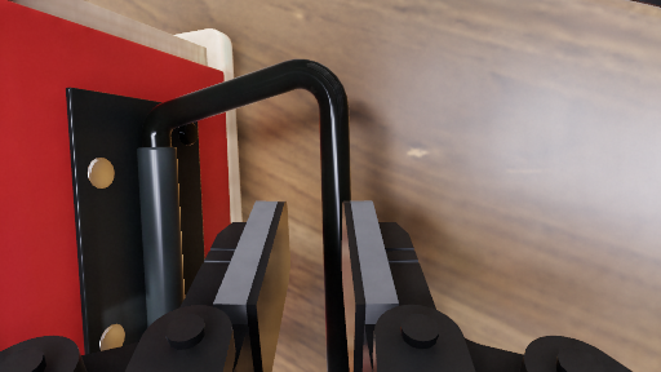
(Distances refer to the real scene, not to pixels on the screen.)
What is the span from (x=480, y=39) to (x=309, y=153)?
0.07 metres

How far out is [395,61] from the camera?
0.15 meters

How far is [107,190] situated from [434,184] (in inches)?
4.06

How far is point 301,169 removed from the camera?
0.16 metres

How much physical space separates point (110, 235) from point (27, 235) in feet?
0.07

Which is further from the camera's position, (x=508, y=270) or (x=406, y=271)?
(x=508, y=270)

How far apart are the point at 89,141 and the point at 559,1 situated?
14.3 centimetres

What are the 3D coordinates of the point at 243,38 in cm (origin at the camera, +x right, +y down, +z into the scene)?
(-3.6, -6.0, 16.9)

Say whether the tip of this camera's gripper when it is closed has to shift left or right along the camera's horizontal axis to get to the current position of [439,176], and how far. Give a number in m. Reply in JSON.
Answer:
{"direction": "right", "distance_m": 0.042}

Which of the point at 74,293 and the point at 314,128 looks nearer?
the point at 74,293

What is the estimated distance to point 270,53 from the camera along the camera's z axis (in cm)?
16.5

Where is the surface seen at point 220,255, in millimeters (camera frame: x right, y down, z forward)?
(-22, 14, 81)

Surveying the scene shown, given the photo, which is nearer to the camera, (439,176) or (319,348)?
(439,176)

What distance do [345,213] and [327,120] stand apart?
0.03 meters

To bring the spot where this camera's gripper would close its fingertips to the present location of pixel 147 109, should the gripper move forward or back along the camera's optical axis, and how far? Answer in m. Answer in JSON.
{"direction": "forward", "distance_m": 0.027}

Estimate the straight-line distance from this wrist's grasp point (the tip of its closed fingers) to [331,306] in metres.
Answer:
0.02

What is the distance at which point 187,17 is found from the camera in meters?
0.18

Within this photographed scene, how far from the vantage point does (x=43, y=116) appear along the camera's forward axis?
93mm

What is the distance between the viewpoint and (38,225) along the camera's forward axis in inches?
3.62

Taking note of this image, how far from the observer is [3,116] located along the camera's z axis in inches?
3.35

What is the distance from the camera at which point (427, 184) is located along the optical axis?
14.8 cm

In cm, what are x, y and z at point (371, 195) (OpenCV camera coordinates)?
(1.5, 0.4, 15.5)

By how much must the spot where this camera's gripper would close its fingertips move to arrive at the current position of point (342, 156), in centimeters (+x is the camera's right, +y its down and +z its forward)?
(0.7, -2.2, 1.0)

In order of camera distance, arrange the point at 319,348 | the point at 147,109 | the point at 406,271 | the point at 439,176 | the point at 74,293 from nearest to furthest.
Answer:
the point at 406,271 < the point at 74,293 < the point at 147,109 < the point at 439,176 < the point at 319,348

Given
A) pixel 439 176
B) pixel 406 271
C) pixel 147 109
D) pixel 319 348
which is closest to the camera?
pixel 406 271

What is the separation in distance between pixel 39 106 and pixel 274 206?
2.26 inches

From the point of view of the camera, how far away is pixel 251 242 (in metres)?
0.08
